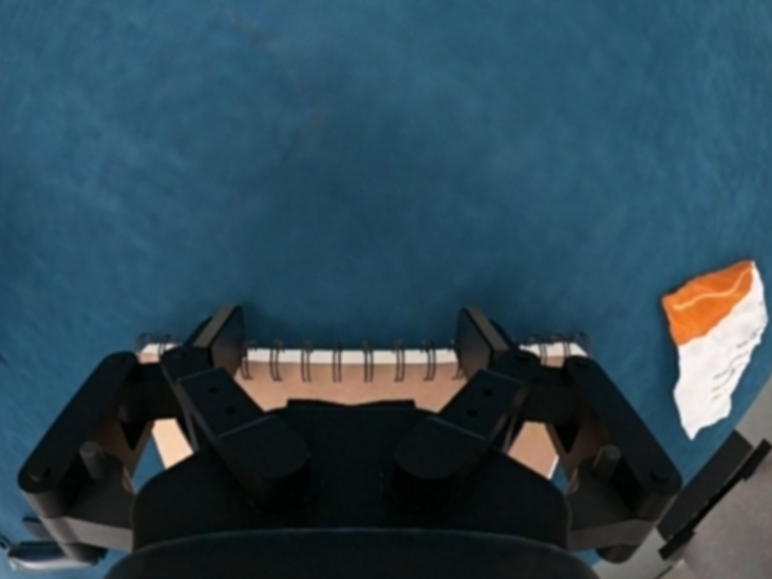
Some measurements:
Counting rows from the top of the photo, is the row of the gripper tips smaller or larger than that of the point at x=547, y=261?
larger
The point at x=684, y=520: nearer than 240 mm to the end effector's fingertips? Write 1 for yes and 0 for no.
0
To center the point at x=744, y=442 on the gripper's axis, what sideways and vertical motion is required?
right: 411 mm and down: 173 mm
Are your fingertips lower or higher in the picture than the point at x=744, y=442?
higher
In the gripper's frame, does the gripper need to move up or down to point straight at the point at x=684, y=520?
down
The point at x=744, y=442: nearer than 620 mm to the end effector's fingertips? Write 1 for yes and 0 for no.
1
